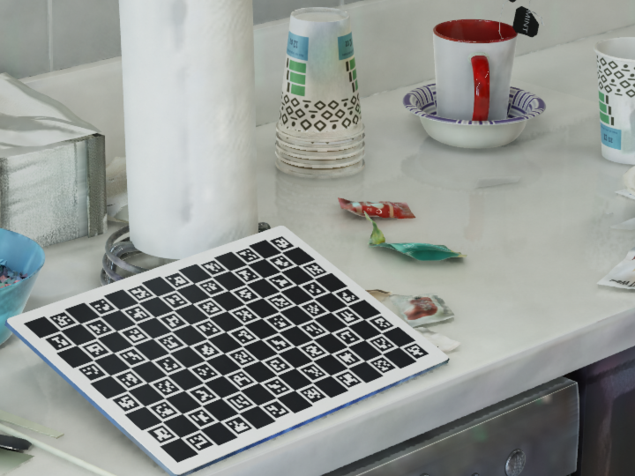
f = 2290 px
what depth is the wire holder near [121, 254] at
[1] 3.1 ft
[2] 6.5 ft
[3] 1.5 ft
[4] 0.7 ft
2
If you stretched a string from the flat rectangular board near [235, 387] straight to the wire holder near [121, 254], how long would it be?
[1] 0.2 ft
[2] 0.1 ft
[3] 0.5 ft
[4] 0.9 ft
4
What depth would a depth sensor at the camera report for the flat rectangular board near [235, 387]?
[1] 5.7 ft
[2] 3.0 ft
1
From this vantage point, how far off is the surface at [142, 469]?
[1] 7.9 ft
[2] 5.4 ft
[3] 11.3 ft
2
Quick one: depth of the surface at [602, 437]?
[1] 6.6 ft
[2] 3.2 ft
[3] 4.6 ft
1
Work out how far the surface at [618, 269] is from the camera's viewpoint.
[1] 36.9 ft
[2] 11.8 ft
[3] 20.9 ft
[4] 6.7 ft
4
